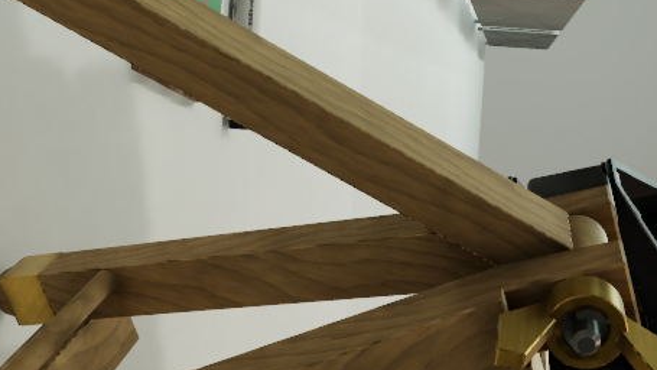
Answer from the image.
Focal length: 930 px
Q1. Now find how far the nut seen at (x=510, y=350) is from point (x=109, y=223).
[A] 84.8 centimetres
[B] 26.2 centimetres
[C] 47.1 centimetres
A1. B

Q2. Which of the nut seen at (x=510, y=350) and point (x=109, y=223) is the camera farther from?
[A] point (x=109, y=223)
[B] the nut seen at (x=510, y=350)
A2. A

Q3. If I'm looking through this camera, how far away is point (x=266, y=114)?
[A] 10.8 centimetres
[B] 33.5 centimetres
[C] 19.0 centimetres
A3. C

